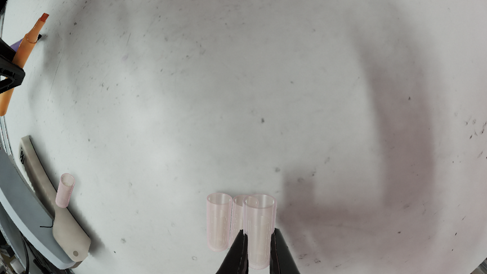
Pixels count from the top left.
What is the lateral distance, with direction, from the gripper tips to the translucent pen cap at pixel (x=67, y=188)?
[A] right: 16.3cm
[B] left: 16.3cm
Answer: [B] left: 16.3cm
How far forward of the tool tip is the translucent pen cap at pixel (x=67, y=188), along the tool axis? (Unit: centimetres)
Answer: 1.4cm
